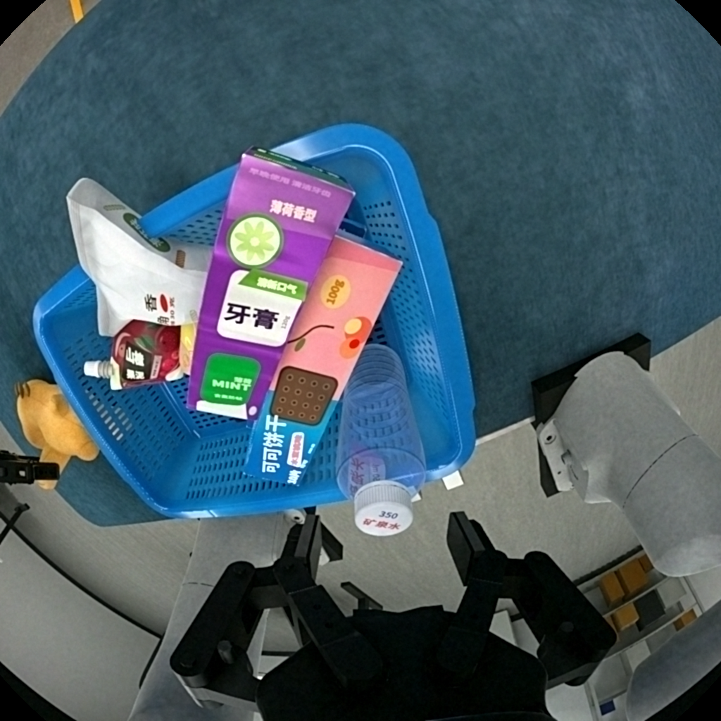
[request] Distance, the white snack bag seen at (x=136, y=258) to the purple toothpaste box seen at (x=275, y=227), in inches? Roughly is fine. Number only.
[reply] 4
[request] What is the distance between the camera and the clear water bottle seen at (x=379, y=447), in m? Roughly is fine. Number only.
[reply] 0.18
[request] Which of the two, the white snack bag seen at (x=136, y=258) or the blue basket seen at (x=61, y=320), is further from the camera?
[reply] blue basket
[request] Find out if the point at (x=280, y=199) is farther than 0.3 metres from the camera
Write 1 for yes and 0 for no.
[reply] 0
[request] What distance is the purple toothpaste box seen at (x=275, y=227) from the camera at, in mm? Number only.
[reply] 144
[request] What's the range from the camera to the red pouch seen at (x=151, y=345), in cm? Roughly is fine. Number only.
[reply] 23
